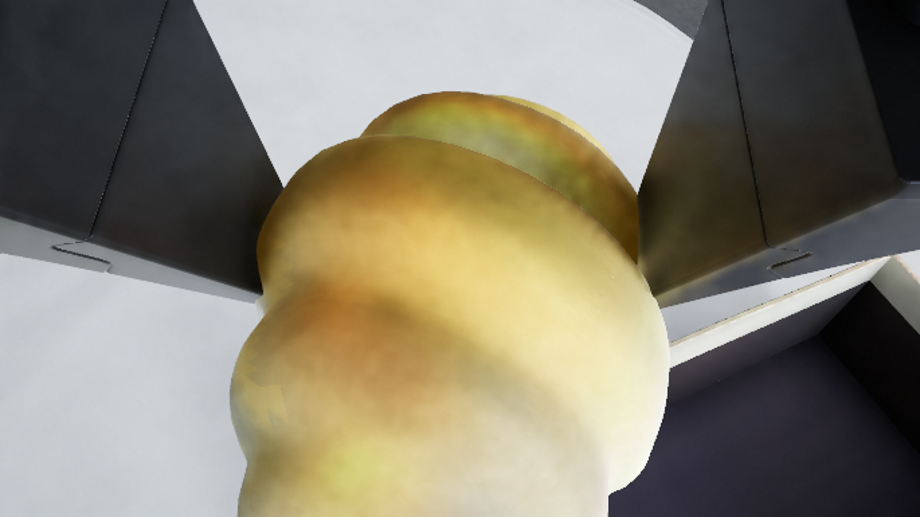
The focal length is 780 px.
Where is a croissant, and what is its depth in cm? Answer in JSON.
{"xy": [387, 462], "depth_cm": 8.9}
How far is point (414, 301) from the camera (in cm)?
9.2
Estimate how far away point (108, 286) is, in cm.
31.2
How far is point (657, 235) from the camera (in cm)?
10.7
